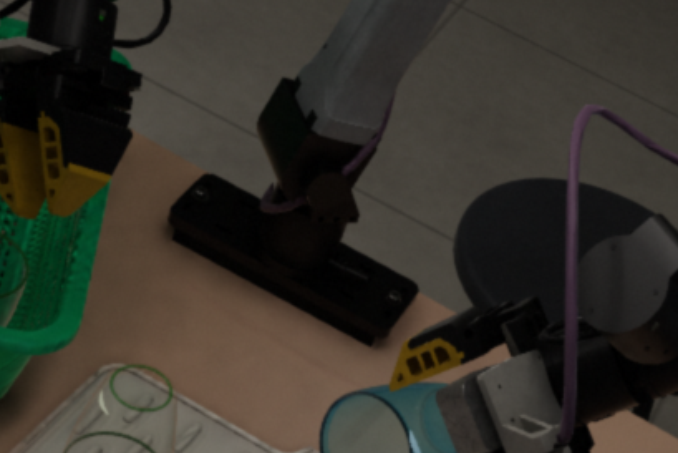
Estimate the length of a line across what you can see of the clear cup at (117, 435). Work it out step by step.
Real span: about 6.8 cm
Opposite edges: (74, 425), (174, 450)
Apparent span = sqrt((174 - 74)^2 + (450 - 425)^2) = 103 px
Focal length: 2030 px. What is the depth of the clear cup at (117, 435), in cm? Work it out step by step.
Distance from the camera = focal length * real span / apparent span = 2030 * 6.8 / 103 = 134.0 cm
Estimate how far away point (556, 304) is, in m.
2.148
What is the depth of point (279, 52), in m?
3.204
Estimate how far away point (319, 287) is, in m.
1.571
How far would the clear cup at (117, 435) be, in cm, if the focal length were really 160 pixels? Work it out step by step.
Distance from the camera = focal length * real span / apparent span = 160 * 6.8 / 103 = 10.6 cm
